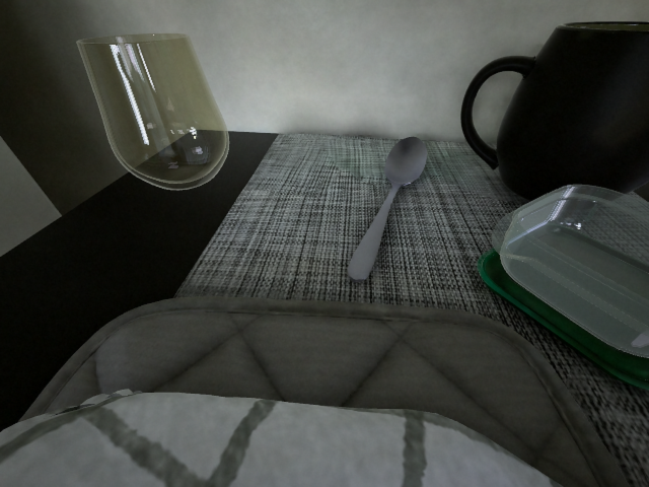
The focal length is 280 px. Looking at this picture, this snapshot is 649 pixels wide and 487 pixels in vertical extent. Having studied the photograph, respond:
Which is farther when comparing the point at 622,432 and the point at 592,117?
the point at 592,117

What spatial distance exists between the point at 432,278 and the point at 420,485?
0.381 feet

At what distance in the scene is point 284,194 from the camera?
0.786 feet

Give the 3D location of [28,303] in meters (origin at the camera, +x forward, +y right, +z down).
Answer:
(0.157, -0.167, 0.034)

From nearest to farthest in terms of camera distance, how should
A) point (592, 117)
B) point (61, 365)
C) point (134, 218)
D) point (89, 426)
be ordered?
point (89, 426) < point (61, 365) < point (592, 117) < point (134, 218)

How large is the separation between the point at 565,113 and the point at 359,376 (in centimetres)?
19.8

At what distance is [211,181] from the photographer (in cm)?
26.2

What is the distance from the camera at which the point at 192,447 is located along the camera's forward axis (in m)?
0.06

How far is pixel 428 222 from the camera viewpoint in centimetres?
20.5

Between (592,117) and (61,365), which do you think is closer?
(61,365)

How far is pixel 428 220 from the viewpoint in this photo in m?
0.21

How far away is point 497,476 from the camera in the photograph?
0.07 m

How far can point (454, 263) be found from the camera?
0.17m

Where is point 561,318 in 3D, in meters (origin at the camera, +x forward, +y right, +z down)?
(0.136, 0.116, 0.036)

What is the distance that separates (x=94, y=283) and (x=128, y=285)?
2.1 centimetres

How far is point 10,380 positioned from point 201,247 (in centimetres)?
10.5

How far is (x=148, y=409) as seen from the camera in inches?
2.70

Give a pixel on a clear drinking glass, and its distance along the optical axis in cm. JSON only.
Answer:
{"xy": [175, 151], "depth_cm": 20.5}

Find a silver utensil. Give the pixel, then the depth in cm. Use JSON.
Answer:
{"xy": [402, 155], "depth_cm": 26.6}
